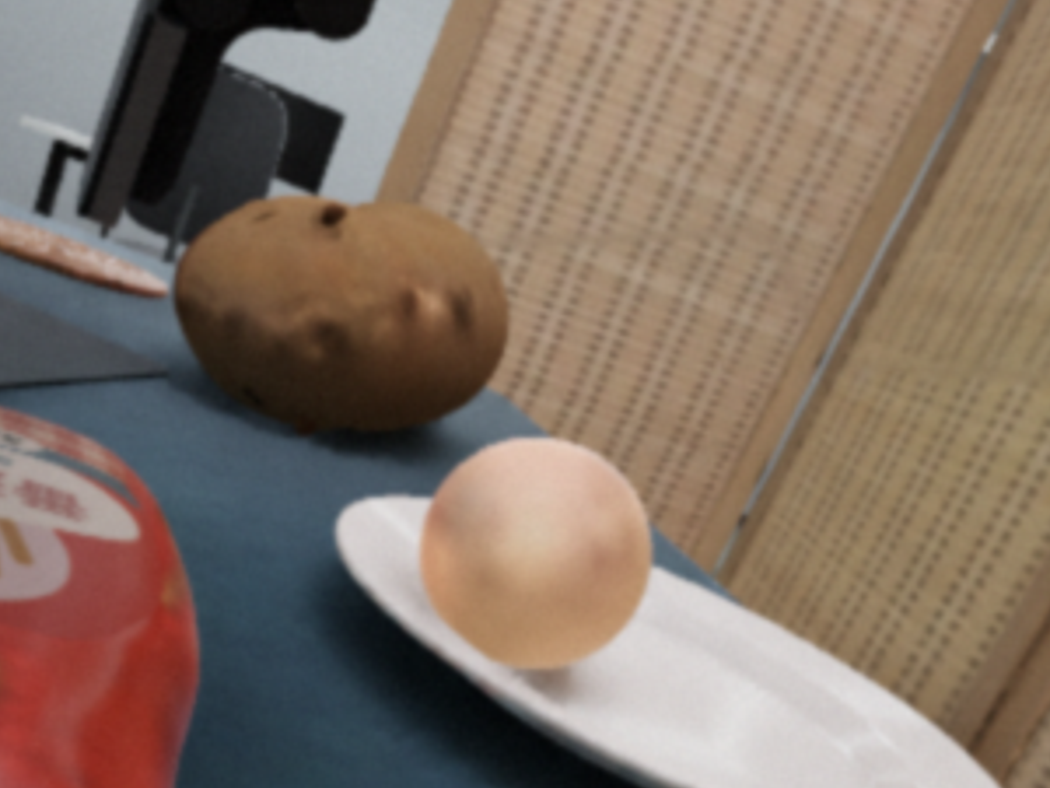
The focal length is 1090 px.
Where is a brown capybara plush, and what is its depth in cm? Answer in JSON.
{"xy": [323, 341], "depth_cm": 46.8}
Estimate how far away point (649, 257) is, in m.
1.08
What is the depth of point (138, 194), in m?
0.19
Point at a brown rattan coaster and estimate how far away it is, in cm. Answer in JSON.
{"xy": [82, 271], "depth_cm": 67.8}
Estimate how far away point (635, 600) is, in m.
0.28
